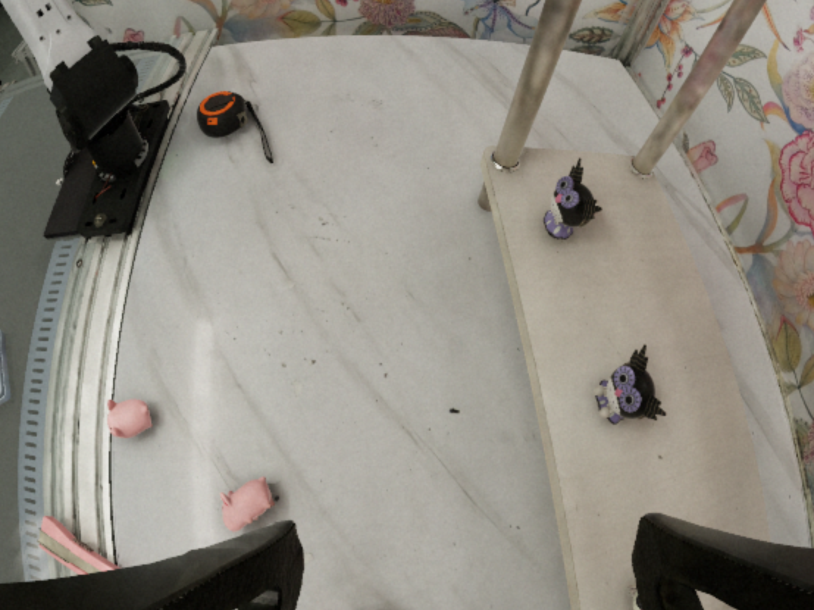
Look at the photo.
The TCP, moving up or down in the tool frame to center on the pink box cutter seen at (65, 541), needs to go 17.6 cm down.
To land the fingertips on the spot at (97, 116), translate the gripper 32.7 cm to the left, 18.6 cm up and 21.5 cm forward.
The photo places the pink box cutter seen at (65, 541) at a depth of 19.2 cm.
Counting only the direction the gripper points, the spot at (282, 384) is ahead of the jaw tips by 24.7 cm.
The Euclidean distance from the gripper fingertips to the spot at (85, 413) is 39.3 cm.
